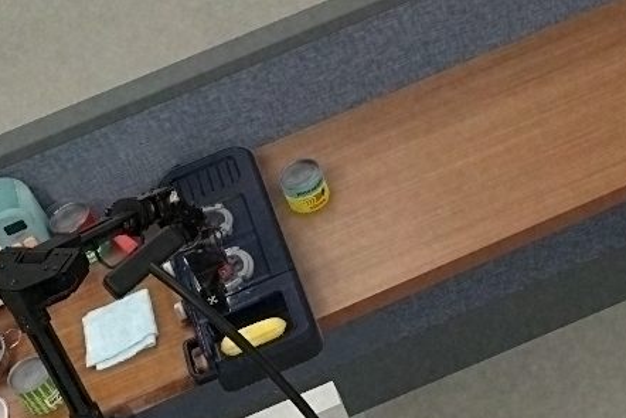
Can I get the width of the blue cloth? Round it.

0.1 meters

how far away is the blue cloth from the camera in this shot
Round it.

1.7 meters

